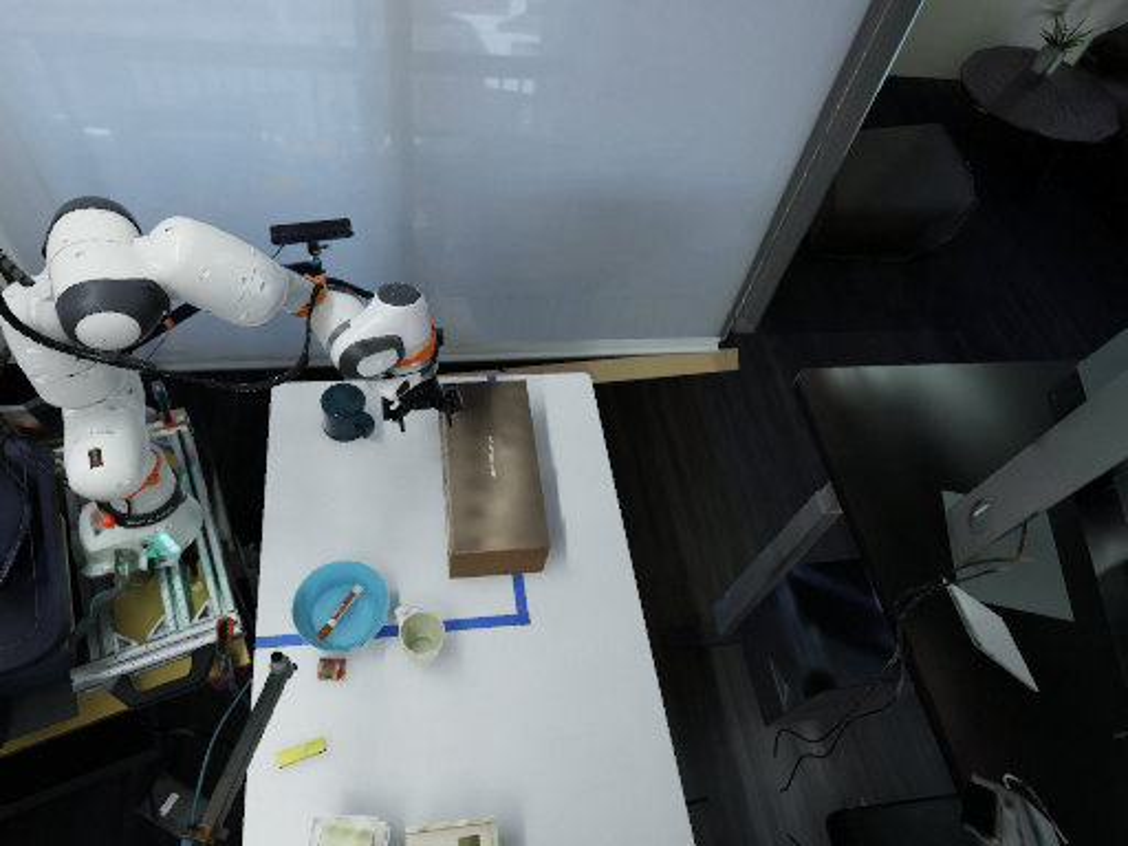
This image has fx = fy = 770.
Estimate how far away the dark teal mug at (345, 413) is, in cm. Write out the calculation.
True size ≈ 12.9 cm
Edges: (339, 383), (352, 440)
Apparent size = √((352 - 339)² + (440 - 383)²) = 58 px
Distance from the camera = focal length · true size / apparent size = 770 · 12.9 / 58 = 171.3 cm
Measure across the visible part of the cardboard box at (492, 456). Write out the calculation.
True size ≈ 42.9 cm
Edges: (487, 381), (500, 574)
Apparent size = √((500 - 487)² + (574 - 381)²) = 193 px
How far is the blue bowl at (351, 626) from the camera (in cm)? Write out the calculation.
True size ≈ 17.6 cm
Edges: (306, 640), (376, 570)
Apparent size = √((376 - 306)² + (640 - 570)²) = 99 px
Distance from the camera = focal length · true size / apparent size = 770 · 17.6 / 99 = 136.9 cm
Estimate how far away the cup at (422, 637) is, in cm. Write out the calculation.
True size ≈ 9.8 cm
Edges: (417, 608), (427, 662)
Apparent size = √((427 - 417)² + (662 - 608)²) = 55 px
Distance from the camera = focal length · true size / apparent size = 770 · 9.8 / 55 = 137.2 cm
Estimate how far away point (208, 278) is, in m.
0.986
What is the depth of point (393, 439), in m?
1.733
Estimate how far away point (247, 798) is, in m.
1.290
